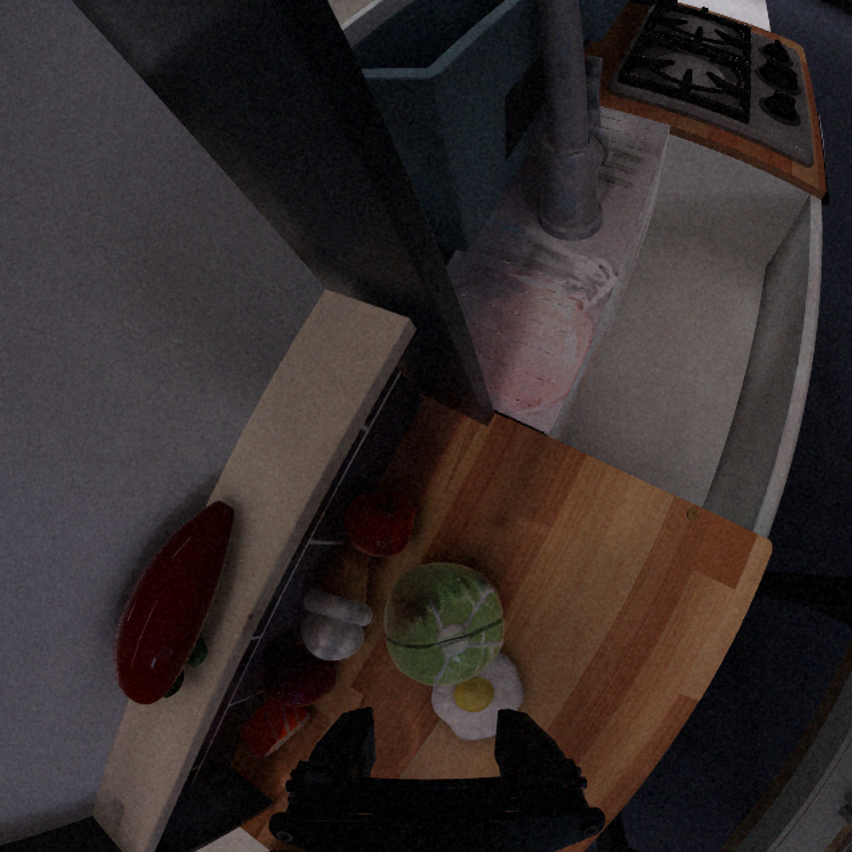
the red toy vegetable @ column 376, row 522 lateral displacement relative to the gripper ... Left: 1.2 inches.
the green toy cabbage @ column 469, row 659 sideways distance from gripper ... Right: 0.6 inches.
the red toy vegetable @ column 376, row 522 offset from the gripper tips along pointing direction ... 2.7 inches.
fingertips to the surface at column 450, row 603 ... 2.3 inches.
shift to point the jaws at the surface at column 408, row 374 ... Left: 0.6 inches, up: 6.5 inches.
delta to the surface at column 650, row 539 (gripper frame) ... Right: 4.9 inches, up: 2.7 inches, forward: 2.6 inches.
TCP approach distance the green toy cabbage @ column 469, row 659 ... 1.1 inches.
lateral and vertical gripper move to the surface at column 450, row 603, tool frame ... Right: 0.3 inches, up: 1.9 inches.
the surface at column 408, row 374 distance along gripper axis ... 3.3 inches.
